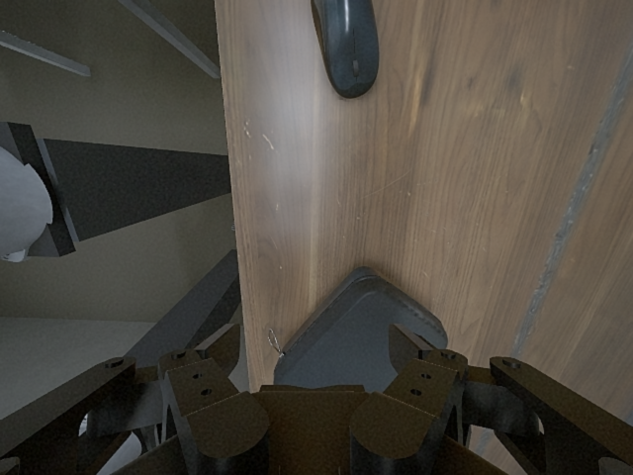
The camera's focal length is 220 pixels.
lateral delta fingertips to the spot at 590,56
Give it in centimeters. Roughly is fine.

Best guess: 31 centimetres to the right.

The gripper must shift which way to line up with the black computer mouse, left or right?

Confirmed: right.

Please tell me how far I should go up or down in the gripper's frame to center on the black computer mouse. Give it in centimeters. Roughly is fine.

26 centimetres up relative to the gripper axis.

